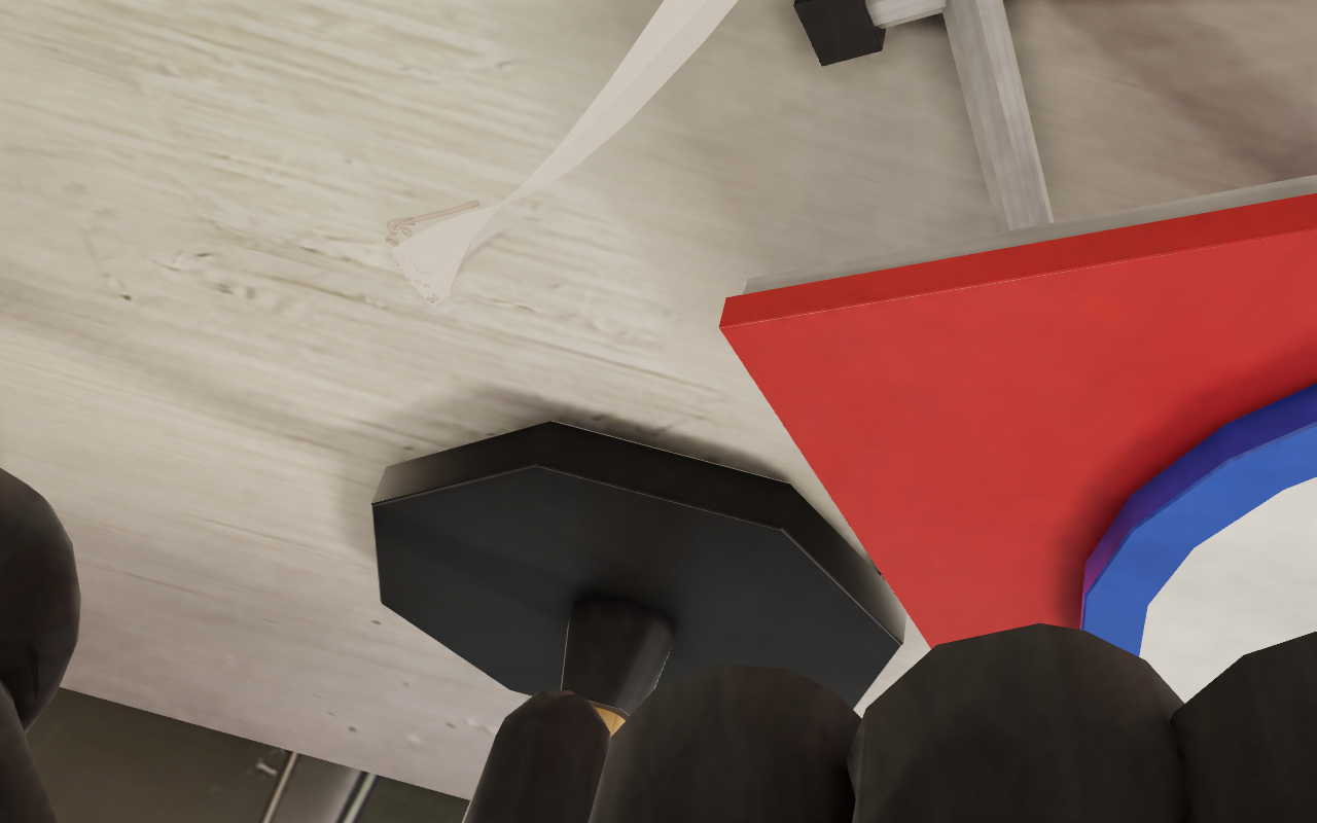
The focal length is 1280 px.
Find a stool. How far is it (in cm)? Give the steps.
Position in the image: (1071, 398)
Edge pixels: (760, 276), (1283, 398)
Span in the image = √((1283 - 760)² + (398 - 276)²) = 537 px
Real span ≈ 6.0 cm
Distance = focal length × real span / span in the image = 1280 × 6.0 / 537 = 14.3 cm
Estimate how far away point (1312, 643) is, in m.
0.06
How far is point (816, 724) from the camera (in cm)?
7.9
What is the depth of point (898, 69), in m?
0.21
